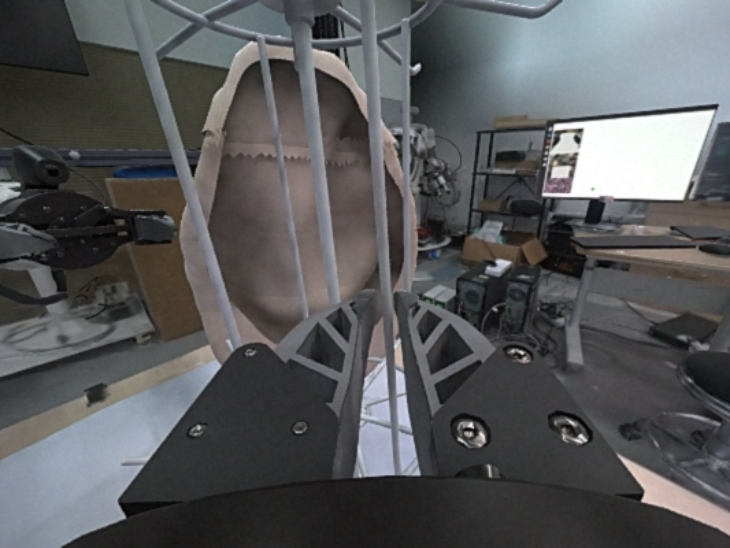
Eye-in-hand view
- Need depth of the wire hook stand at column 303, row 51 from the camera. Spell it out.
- One hundred four millimetres.
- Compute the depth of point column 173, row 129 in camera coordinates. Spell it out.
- Eighty-eight millimetres.
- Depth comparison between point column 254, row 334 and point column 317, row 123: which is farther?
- Point column 254, row 334.
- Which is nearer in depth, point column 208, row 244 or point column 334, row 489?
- Point column 334, row 489.
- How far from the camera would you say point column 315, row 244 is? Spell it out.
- Two hundred forty-eight millimetres.
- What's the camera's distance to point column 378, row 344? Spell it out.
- Two hundred eighty-five millimetres.
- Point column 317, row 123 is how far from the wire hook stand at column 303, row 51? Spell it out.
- Twenty-three millimetres.
